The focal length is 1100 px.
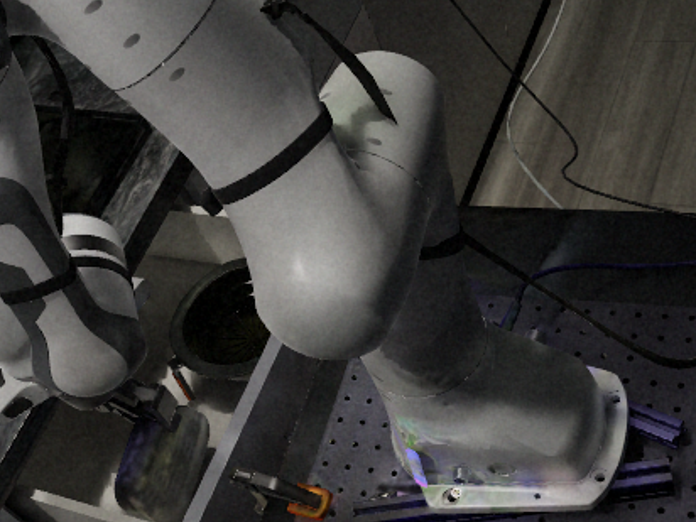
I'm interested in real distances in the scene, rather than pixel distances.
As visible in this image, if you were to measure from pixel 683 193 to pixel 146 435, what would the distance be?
1311 mm

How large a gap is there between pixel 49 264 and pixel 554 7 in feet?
6.456

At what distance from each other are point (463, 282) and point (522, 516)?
262 millimetres

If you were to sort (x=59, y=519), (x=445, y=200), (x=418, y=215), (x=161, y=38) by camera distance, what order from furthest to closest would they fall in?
1. (x=59, y=519)
2. (x=445, y=200)
3. (x=418, y=215)
4. (x=161, y=38)

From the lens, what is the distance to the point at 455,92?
220.2 centimetres

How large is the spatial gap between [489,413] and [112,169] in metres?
0.663

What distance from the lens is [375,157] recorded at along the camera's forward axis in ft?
2.512

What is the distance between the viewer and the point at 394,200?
0.755 m

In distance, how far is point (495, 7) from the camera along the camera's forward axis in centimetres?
234.1

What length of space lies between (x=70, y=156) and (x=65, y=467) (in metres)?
0.402

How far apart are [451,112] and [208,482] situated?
1236mm

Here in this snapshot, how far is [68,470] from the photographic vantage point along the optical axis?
1389 mm

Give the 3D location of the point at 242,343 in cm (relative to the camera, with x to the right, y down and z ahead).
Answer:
(-13.6, 10.7, 141.3)

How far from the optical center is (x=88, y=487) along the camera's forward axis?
136.3 centimetres

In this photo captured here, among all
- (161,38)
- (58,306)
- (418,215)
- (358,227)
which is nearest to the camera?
(161,38)

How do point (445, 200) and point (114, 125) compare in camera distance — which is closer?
point (445, 200)

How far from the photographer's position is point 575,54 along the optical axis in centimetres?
248.0

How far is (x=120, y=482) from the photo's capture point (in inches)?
48.14

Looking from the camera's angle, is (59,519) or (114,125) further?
(114,125)

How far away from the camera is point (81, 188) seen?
4.517 ft

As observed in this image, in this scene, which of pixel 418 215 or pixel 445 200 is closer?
pixel 418 215

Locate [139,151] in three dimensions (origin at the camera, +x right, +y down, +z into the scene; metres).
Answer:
(-0.273, -0.144, 1.431)

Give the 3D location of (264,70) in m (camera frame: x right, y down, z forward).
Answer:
(-0.053, -0.120, 0.693)
